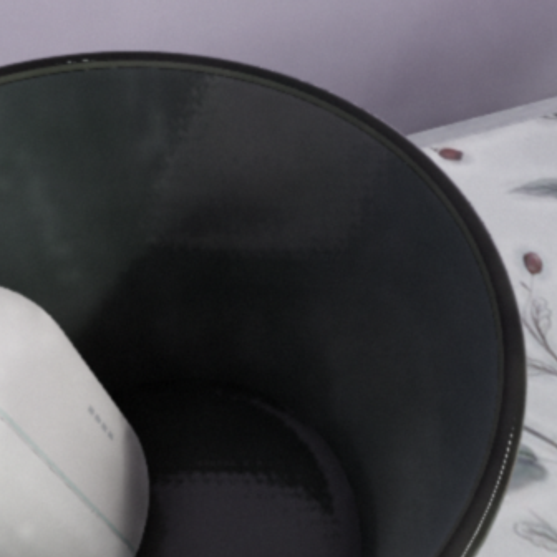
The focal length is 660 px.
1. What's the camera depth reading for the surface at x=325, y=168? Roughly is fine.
The depth of the surface at x=325, y=168 is 0.10m.
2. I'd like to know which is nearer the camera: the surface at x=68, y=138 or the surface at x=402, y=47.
Of the two, the surface at x=68, y=138 and the surface at x=402, y=47, the one nearest the camera is the surface at x=68, y=138.
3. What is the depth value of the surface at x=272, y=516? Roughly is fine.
From the lens, the surface at x=272, y=516 is about 0.14m away.
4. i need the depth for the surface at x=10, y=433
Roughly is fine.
The distance between the camera and the surface at x=10, y=433 comes out to 0.09m.
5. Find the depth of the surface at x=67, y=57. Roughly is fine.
The surface at x=67, y=57 sits 0.10m from the camera.
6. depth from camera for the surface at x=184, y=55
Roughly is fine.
The camera depth at the surface at x=184, y=55 is 0.10m.
